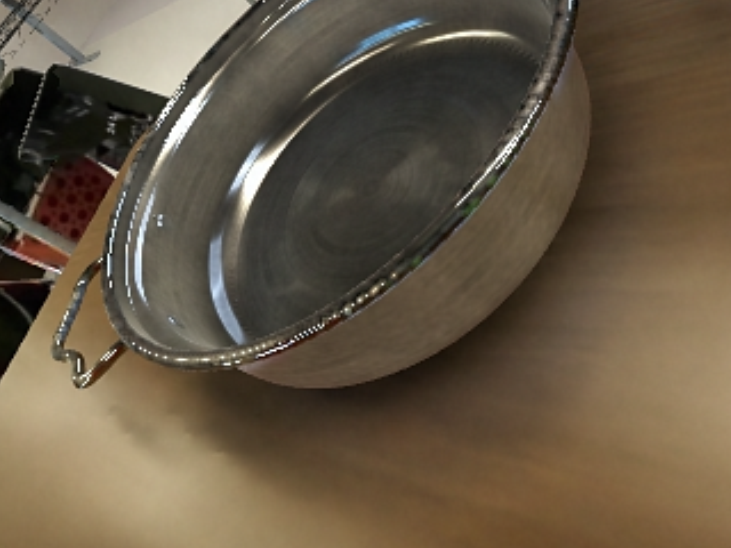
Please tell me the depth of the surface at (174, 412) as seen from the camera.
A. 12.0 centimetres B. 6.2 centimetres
A

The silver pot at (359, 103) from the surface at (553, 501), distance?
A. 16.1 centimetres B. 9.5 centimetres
B

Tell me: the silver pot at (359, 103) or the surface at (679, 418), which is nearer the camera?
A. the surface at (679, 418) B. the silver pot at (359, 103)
A

